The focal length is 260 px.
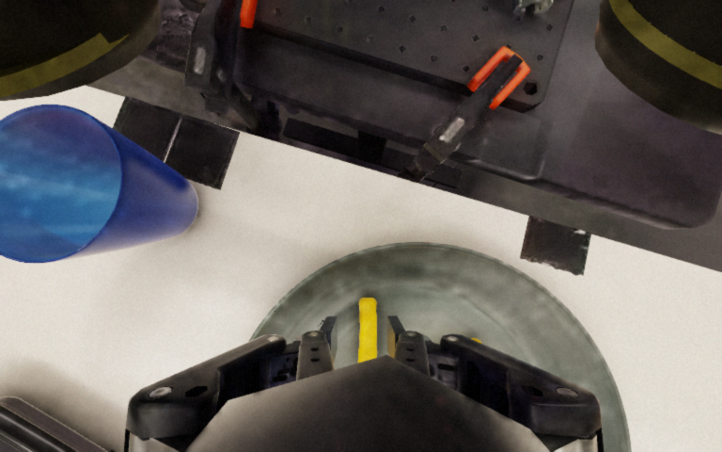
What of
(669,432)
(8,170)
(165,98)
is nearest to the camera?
(8,170)

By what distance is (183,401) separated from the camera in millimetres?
71

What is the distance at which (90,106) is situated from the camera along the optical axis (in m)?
0.210

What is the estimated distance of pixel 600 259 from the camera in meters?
0.199

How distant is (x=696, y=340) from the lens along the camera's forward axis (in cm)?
19.4

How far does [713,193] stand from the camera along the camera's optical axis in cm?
20.1

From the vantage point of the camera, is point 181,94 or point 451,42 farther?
point 181,94

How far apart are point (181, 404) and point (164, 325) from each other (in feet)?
0.539

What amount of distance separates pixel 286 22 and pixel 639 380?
0.383 metres

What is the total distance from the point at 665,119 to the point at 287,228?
313mm

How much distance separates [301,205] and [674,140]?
30.0 centimetres

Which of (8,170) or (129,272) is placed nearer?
(8,170)

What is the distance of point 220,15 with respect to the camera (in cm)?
17.1

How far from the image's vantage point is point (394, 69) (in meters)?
0.203

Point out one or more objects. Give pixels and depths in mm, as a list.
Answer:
- yellow stick (368, 323): 176 mm
- blue cup (50, 160): 150 mm

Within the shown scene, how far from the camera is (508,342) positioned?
0.618 ft

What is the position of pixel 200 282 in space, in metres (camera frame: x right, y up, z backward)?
(-0.124, -0.044, -0.199)

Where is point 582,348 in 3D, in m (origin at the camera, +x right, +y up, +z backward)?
(0.142, -0.079, -0.165)
